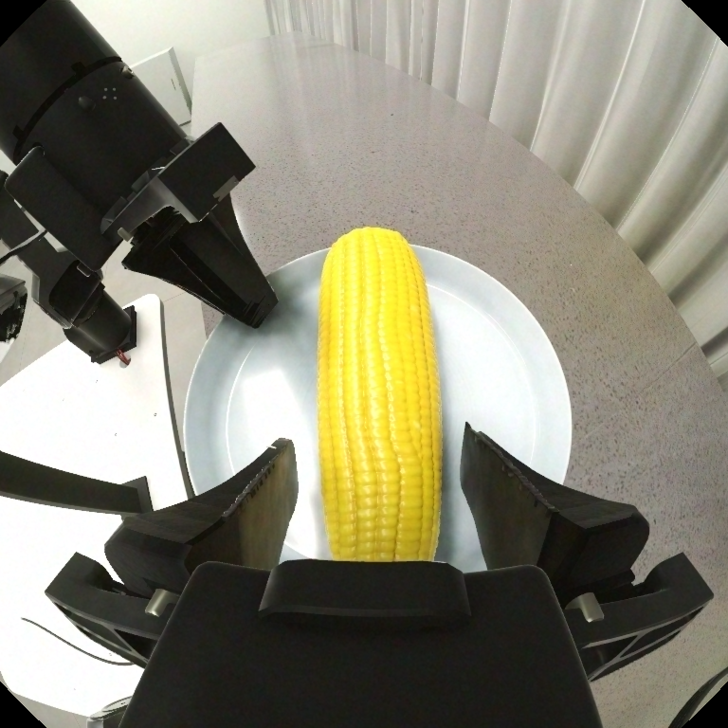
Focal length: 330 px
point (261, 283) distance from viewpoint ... 147 mm
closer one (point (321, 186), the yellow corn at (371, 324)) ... The yellow corn at (371, 324)
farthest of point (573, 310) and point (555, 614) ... Point (573, 310)
